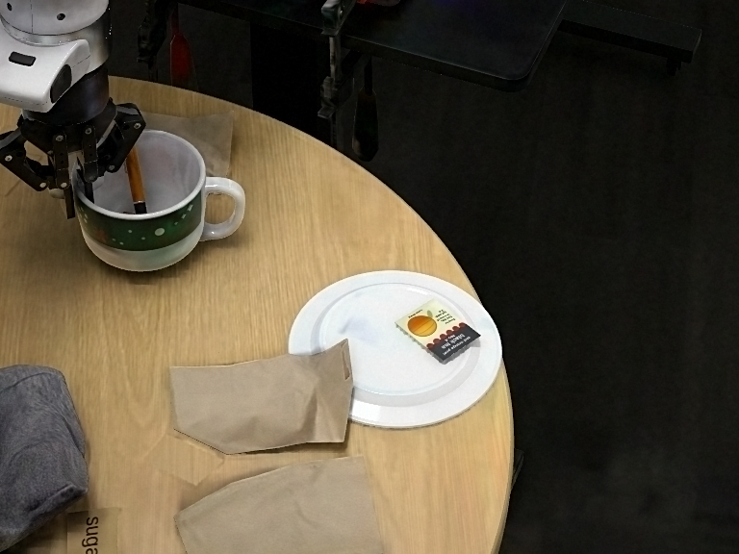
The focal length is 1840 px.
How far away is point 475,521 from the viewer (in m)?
1.494

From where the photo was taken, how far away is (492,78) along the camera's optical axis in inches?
70.89

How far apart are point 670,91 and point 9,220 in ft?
5.126

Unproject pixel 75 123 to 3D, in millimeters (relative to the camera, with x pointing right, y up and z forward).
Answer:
(-245, 128, 1537)

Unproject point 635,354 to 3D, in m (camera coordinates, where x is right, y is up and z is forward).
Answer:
(0.379, -0.110, 2.613)

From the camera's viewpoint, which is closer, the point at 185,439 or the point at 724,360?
the point at 185,439

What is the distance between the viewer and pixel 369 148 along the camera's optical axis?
1999mm

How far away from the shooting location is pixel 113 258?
5.428ft

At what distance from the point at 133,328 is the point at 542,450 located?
0.976 m

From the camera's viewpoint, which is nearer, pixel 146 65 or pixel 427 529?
pixel 427 529

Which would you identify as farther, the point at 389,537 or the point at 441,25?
the point at 441,25

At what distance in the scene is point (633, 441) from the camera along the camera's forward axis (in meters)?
2.499

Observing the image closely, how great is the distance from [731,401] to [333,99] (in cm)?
94.8

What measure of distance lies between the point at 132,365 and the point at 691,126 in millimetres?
1577

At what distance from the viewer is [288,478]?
152.0 centimetres

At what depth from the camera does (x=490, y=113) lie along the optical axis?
2977 mm

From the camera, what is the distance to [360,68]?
1.897 metres

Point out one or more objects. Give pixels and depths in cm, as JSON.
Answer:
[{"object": "white plate", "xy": [359, 310], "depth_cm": 164.3}]
